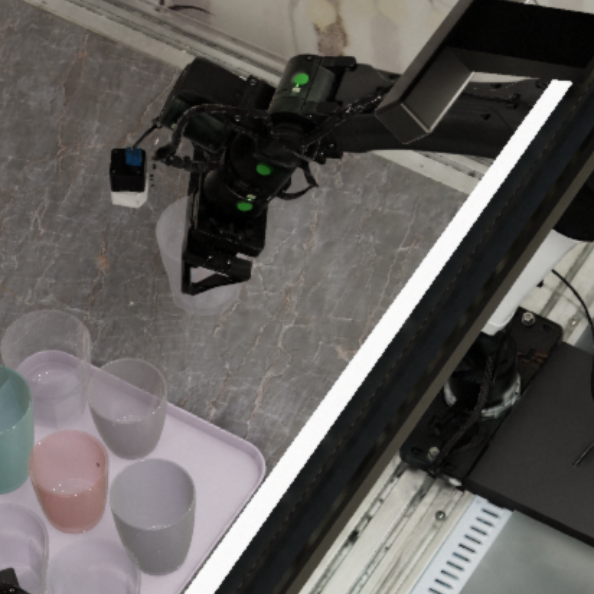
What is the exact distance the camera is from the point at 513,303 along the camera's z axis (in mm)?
2961

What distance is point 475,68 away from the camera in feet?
7.20

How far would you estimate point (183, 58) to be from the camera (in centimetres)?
344.1

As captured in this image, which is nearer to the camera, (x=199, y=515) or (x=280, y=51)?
(x=199, y=515)

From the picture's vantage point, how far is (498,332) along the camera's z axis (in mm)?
2992

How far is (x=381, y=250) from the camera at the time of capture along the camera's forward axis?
3260mm

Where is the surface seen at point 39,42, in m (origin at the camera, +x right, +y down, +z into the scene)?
(-0.265, -0.262, 3.435)

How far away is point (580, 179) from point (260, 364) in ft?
3.55

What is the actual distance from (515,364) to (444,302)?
101.8cm

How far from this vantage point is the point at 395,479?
10.189 ft

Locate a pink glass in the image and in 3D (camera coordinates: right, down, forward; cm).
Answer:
[71, 502], at (-20.4, 18.5, 300.4)

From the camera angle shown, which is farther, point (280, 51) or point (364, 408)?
point (280, 51)

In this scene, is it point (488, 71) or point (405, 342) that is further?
point (488, 71)

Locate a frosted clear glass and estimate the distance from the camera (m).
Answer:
(157,490), 3.028 m

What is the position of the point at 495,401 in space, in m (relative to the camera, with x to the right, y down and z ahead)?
(0.184, 0.097, 3.086)

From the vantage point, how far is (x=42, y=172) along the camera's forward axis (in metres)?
3.33

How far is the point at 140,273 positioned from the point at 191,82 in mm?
419

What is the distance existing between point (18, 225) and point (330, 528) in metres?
1.38

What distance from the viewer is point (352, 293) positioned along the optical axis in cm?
322.9
